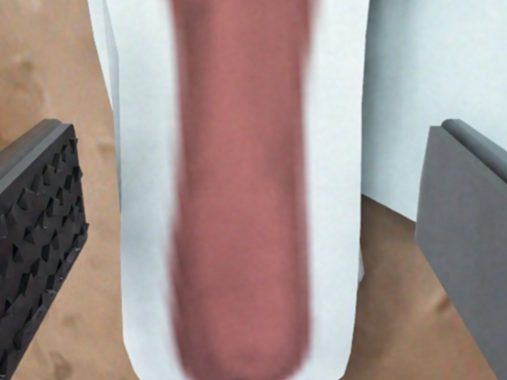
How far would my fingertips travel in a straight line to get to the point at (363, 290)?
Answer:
Around 0.070 meters.
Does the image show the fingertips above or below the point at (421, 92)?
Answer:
Below.
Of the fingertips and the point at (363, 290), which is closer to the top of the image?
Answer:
The fingertips.
